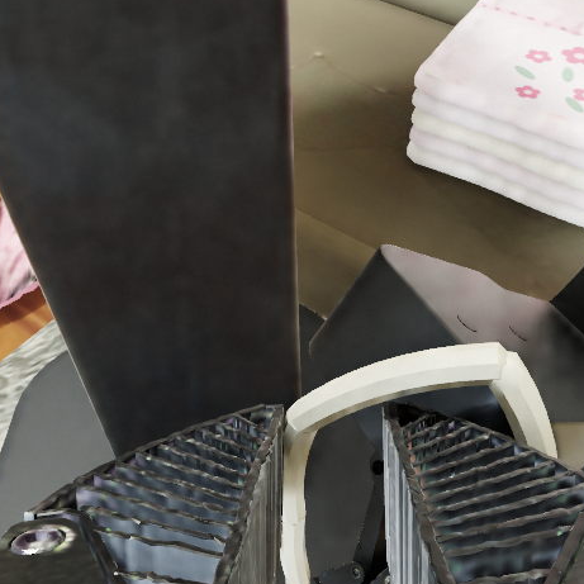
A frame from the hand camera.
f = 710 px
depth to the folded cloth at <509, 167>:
83 cm.
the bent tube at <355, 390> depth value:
11 cm.
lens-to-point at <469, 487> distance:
9 cm.
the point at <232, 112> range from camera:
35 cm.
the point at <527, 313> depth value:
16 cm.
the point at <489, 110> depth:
79 cm.
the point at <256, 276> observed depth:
44 cm.
